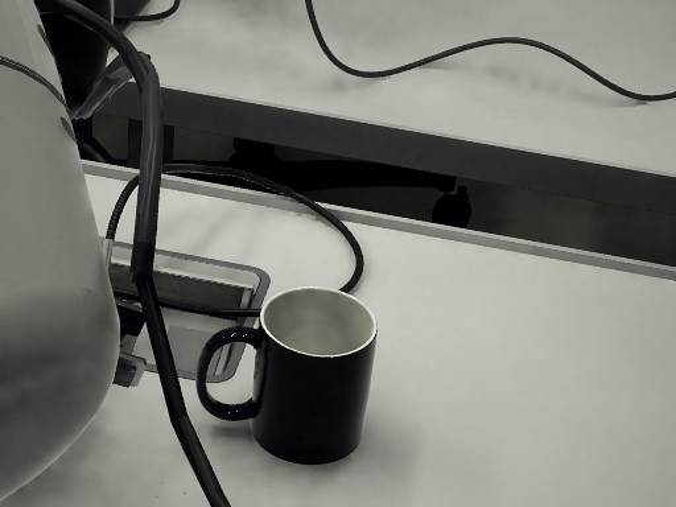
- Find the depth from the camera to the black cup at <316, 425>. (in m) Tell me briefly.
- Looks like 1.11 metres.
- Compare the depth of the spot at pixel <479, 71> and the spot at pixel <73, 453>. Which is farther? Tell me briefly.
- My answer is the spot at pixel <479, 71>.
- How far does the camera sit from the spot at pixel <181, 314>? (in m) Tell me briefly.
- 1.31 metres.
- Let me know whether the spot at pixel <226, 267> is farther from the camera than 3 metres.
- Nope
